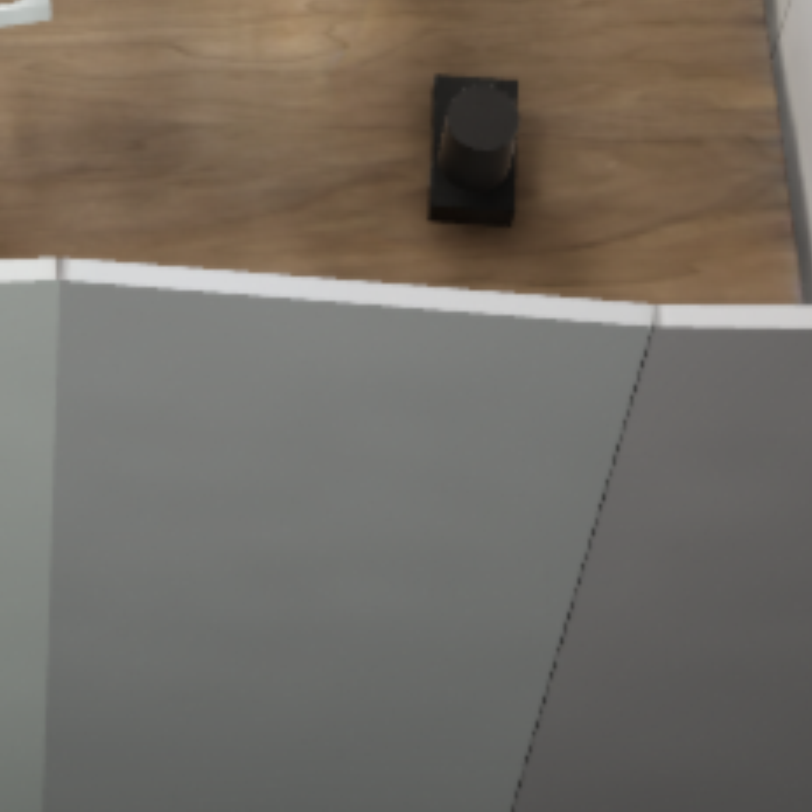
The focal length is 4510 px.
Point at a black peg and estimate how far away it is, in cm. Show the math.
Position in the image: (474, 180)
Edges: (470, 223), (475, 77)
Span in pixels = sqrt((475 - 470)^2 + (223 - 77)^2) = 146 px
Physical span: about 12.1 cm
Distance = focal length * physical span / span in pixels = 4510 * 12.1 / 146 = 373.8 cm
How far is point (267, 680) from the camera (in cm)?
365.8
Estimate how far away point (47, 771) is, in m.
3.92
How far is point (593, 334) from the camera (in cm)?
302.1
